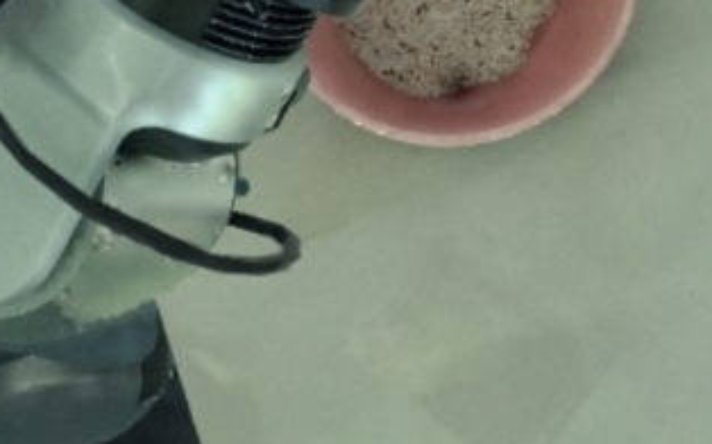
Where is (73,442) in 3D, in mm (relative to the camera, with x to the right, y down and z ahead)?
(-152, 119, 1548)

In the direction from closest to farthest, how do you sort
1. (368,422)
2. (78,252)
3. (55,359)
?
(78,252) → (368,422) → (55,359)

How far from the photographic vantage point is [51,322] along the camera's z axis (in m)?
0.658

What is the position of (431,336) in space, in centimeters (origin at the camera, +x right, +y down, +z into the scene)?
(2.7, 4.1, 102.8)

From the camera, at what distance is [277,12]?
622 mm

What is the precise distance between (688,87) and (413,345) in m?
0.139

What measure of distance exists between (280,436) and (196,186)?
0.363m

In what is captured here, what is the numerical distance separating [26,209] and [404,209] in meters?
0.414

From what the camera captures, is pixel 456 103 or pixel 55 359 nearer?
pixel 456 103

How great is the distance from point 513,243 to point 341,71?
8.8 centimetres

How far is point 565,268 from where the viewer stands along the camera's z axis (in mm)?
1034

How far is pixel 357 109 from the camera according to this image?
1015 mm

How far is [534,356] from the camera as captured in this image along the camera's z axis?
1026mm

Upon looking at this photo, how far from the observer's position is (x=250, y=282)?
3.386 ft

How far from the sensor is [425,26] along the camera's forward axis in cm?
103.9

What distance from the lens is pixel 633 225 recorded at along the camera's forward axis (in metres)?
1.038
